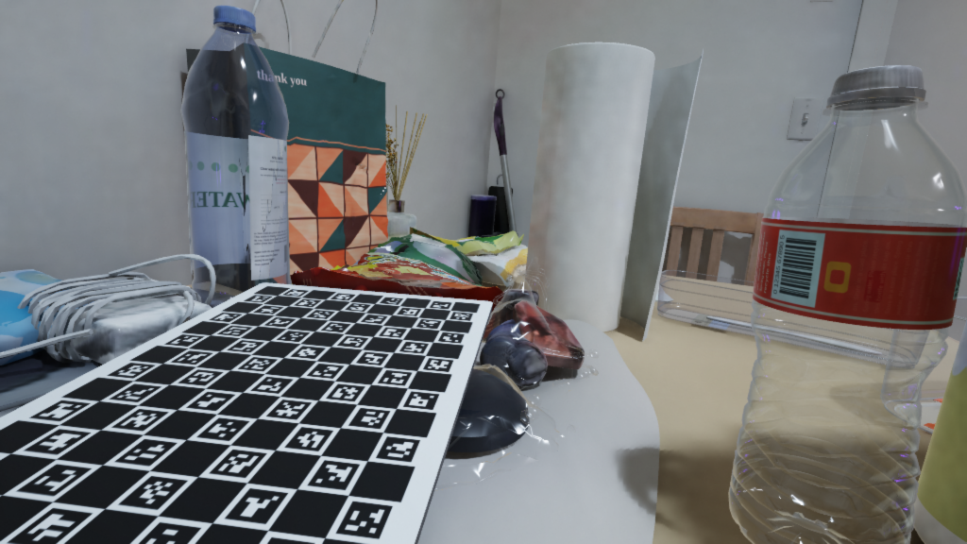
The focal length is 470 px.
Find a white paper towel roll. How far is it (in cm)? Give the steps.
Location: (595, 136)
Endpoints: (535, 169), (675, 195)
Size in the image = sqrt((675 - 535)^2 + (195 - 169)^2) = 142 px
True size ≈ 14.7 cm
Distance = focal length * true size / size in the image = 470 * 14.7 / 142 = 48.7 cm
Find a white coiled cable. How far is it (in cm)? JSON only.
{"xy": [117, 314], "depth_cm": 33.2}
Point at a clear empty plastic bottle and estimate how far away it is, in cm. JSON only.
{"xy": [880, 280], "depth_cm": 16.5}
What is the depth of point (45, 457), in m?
0.190
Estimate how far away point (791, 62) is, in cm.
133.3
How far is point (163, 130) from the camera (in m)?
0.534
